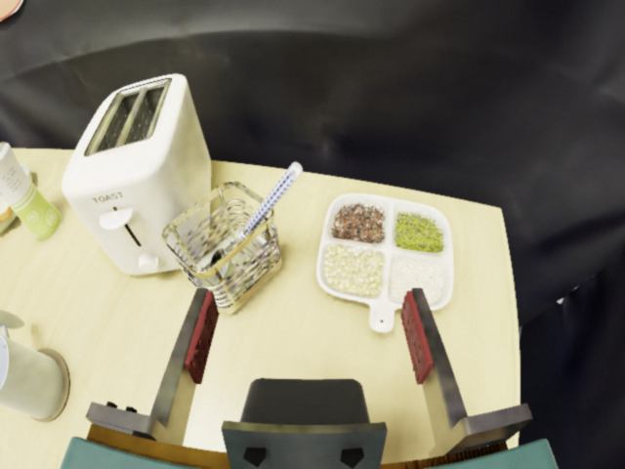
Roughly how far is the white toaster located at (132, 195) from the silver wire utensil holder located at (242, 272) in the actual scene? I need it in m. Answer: about 0.130 meters
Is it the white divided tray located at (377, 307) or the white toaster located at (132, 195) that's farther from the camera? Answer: the white divided tray
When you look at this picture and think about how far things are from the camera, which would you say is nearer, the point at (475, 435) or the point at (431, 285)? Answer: the point at (475, 435)
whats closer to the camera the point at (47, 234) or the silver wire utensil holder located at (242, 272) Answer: the silver wire utensil holder located at (242, 272)
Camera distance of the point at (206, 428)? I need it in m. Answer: about 0.268 meters
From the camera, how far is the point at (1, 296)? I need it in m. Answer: about 0.339 meters
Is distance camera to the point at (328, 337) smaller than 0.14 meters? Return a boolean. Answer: false
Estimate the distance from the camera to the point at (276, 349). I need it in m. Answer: about 0.321 meters
